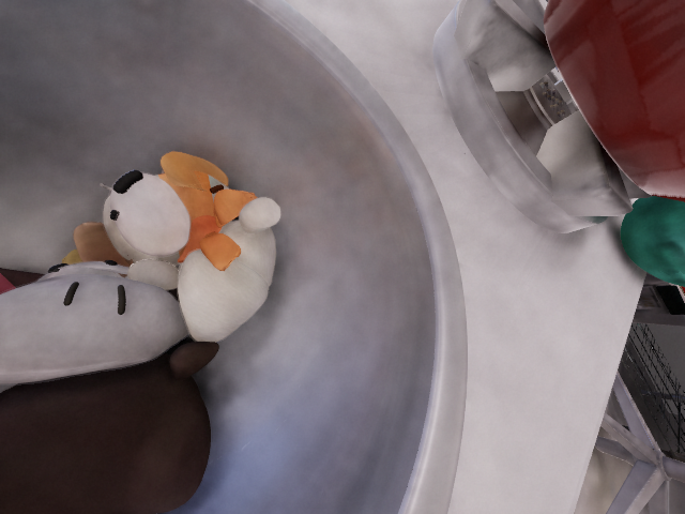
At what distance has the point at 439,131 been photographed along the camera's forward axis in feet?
0.266

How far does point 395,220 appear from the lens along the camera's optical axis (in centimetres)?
7.2

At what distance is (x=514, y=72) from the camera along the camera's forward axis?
3.45 inches

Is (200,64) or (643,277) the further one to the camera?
(643,277)

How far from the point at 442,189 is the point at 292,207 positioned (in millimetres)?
61

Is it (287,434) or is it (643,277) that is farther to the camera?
(643,277)

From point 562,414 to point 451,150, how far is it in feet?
0.319

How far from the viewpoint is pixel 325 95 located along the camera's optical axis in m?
0.069

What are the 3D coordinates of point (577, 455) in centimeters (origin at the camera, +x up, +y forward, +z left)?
(-6.2, 6.7, -7.4)

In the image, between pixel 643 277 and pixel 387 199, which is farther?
pixel 643 277

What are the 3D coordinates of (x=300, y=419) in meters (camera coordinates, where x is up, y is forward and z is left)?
(-0.052, 0.068, 0.013)

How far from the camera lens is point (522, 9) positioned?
10.4 cm

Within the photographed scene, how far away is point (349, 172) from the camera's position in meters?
0.080

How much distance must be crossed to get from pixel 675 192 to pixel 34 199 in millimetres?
205

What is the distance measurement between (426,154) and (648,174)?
0.071 metres

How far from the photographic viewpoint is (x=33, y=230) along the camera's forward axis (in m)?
0.067

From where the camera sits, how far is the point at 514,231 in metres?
0.086
